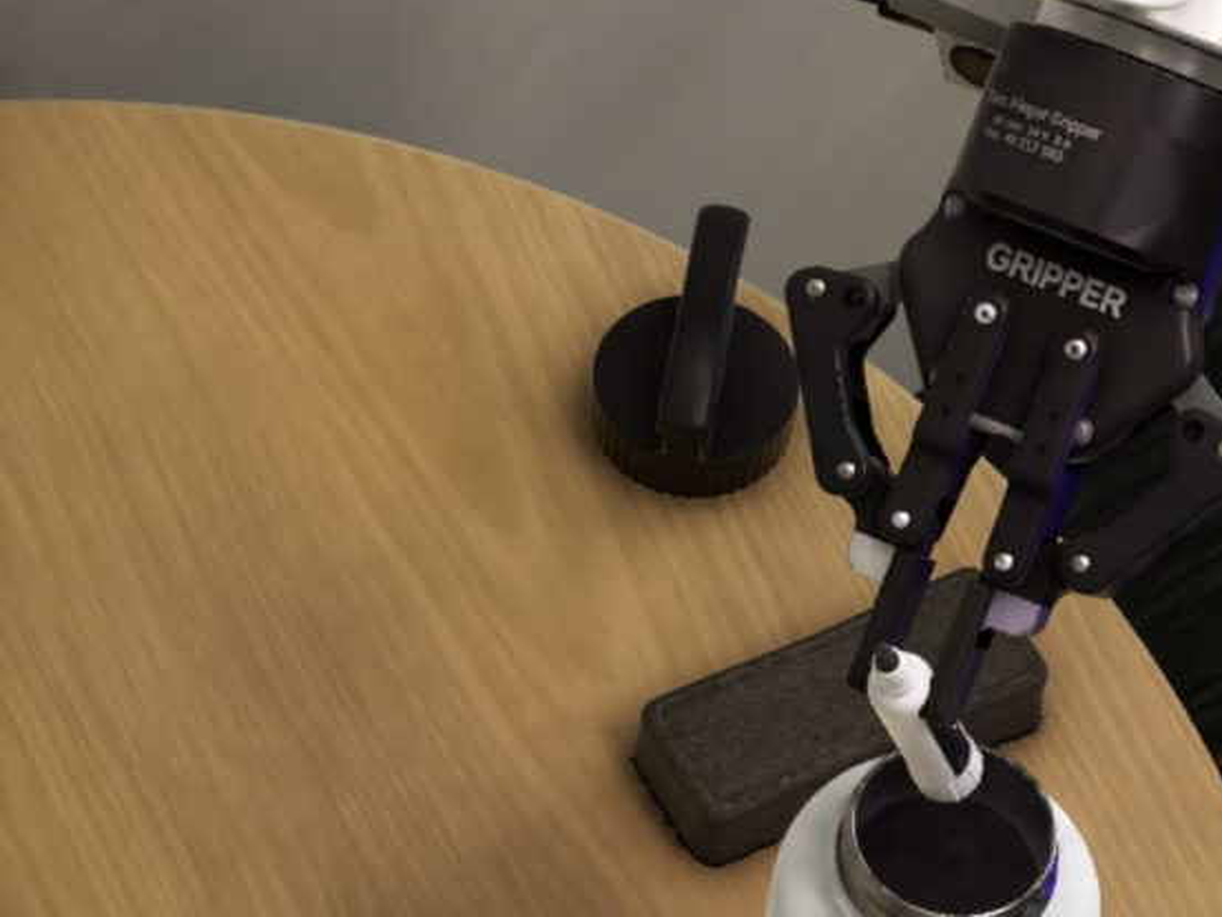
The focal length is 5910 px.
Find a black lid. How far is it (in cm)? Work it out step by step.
Pixel: (678, 410)
Edges: (588, 391), (776, 331)
Apparent size = √((776 − 588)² + (391 − 331)²) = 197 px
Physical size ≈ 6.7 cm
Depth = focal length × physical size / apparent size = 5910 × 6.7 / 197 = 201.0 cm
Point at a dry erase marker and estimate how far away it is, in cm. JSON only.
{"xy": [899, 676], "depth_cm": 148.8}
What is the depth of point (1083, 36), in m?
1.488
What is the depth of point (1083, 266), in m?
1.502
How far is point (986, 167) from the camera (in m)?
1.491
